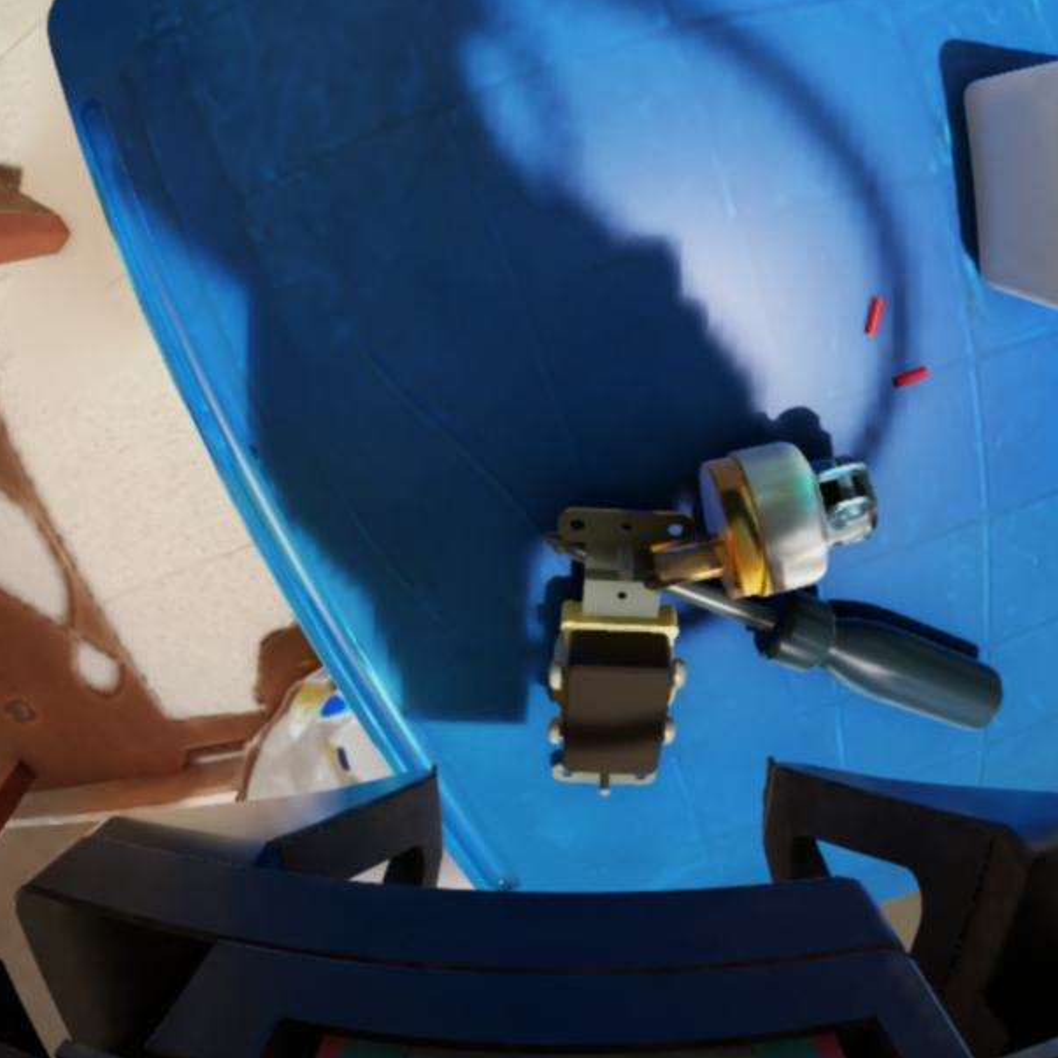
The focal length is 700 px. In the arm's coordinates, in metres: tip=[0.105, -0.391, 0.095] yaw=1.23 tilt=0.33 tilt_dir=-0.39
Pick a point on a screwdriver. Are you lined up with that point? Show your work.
Screwdriver: at (913, 671)
Where the gripper would land: (592, 608)
Error right in the picture ≈ 0.095 m
Error up in the picture ≈ -0.020 m
Picture right, in the arm's axes = (cos(yaw), sin(yaw)) = (cos(1.23), sin(1.23)) = (0.334, 0.942)
Picture up, in the arm's axes = (-sin(yaw), cos(yaw)) = (-0.942, 0.334)
Move = error right · picture right + error up · picture up = 0.095 · (0.334, 0.942) + (-0.020) · (-0.942, 0.334) = (0.051, 0.083) m
Goal = tip + move = (0.105, -0.391) + (0.051, 0.083) = (0.156, -0.308) m
Length of the move = √(0.051² + 0.083²) = 0.097 m
Lined up (within 0.02 m)? 0.097 ≥ 0.02, so no
